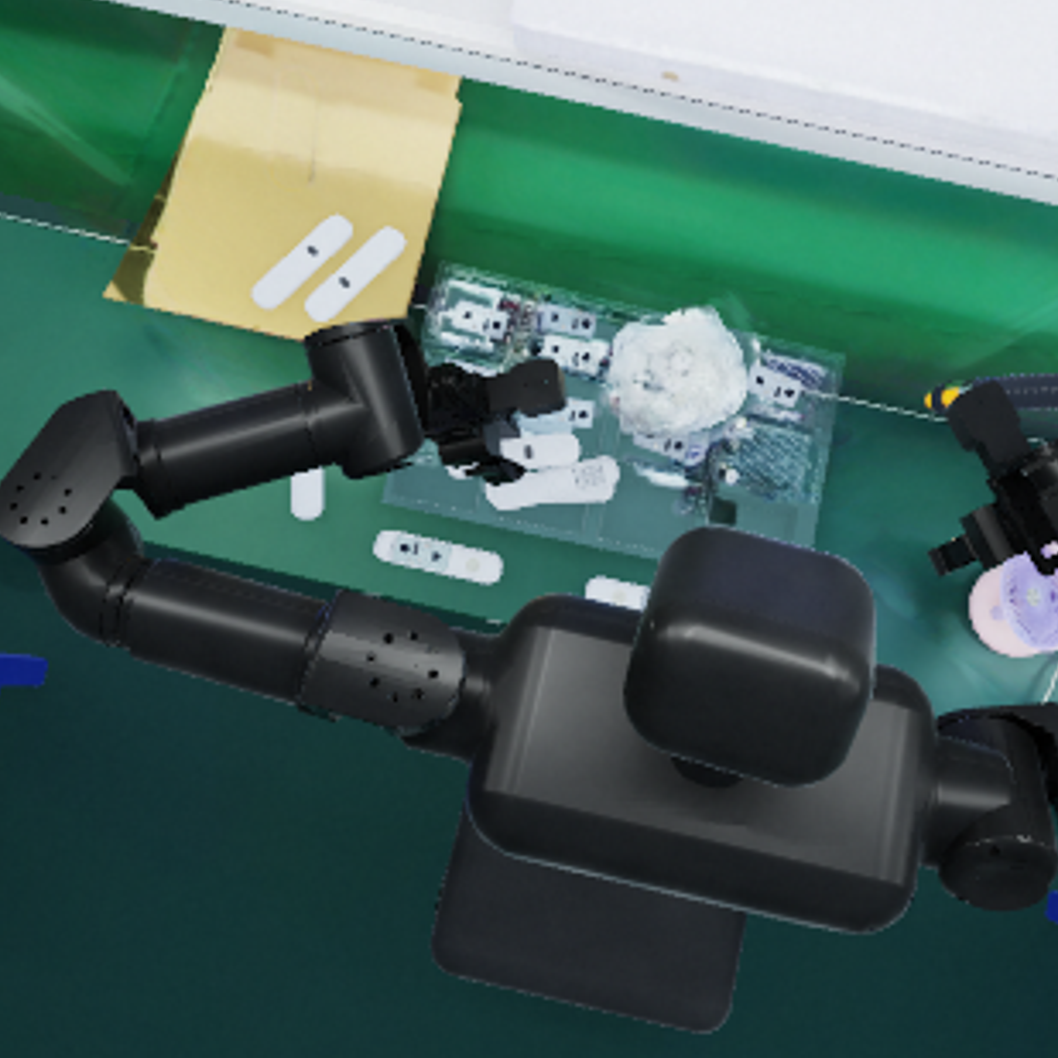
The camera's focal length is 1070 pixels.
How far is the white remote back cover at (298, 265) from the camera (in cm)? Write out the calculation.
Real span ≈ 15.7 cm
Edges: (257, 304), (348, 219)
Apparent span = sqrt((348 - 257)^2 + (304 - 219)^2) = 125 px
Depth = focal length * real span / apparent span = 1070 * 15.7 / 125 = 134.4 cm
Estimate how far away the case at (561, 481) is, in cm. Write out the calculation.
Real span ≈ 15.0 cm
Edges: (493, 498), (617, 469)
Apparent span = sqrt((617 - 493)^2 + (498 - 469)^2) = 127 px
Depth = focal length * real span / apparent span = 1070 * 15.0 / 127 = 126.4 cm
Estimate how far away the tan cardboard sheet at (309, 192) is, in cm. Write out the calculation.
Real span ≈ 33.7 cm
Edges: (171, 162), (430, 219)
Apparent span = sqrt((430 - 171)^2 + (219 - 162)^2) = 265 px
Depth = focal length * real span / apparent span = 1070 * 33.7 / 265 = 136.1 cm
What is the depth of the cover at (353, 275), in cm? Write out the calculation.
Real span ≈ 15.1 cm
Edges: (312, 317), (396, 233)
Apparent span = sqrt((396 - 312)^2 + (317 - 233)^2) = 119 px
Depth = focal length * real span / apparent span = 1070 * 15.1 / 119 = 135.8 cm
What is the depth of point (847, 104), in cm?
83.4
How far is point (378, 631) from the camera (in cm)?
77.2
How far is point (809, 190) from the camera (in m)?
1.42
